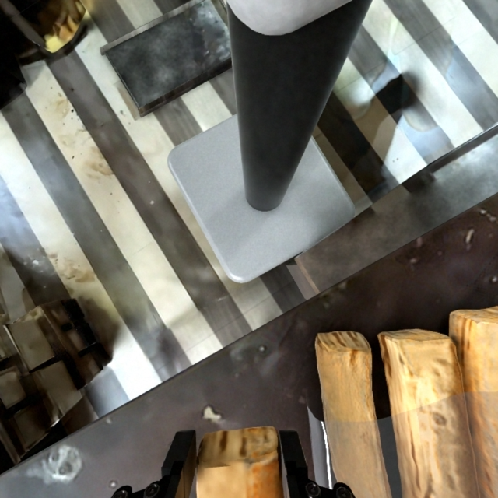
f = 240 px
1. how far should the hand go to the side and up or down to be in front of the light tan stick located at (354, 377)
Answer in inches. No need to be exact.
That's 3 inches to the right and 0 inches up.
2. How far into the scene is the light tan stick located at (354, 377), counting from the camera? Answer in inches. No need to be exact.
It's about 6 inches away.
